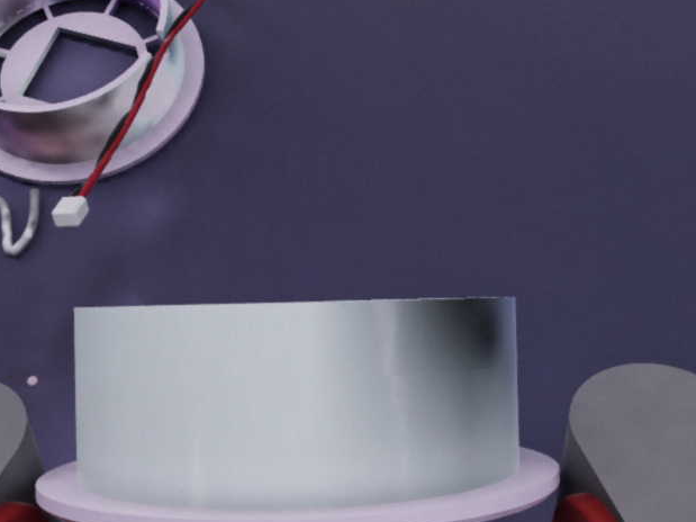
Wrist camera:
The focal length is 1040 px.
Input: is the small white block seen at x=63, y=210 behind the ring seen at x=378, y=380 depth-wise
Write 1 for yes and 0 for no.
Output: 1
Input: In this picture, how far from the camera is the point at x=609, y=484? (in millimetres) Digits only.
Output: 105
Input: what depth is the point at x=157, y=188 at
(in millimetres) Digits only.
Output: 222
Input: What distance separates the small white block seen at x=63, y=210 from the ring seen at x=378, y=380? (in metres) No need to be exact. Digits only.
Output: 0.07
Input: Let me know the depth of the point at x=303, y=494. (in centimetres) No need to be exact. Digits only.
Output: 9
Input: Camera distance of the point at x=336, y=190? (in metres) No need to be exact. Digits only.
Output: 0.22
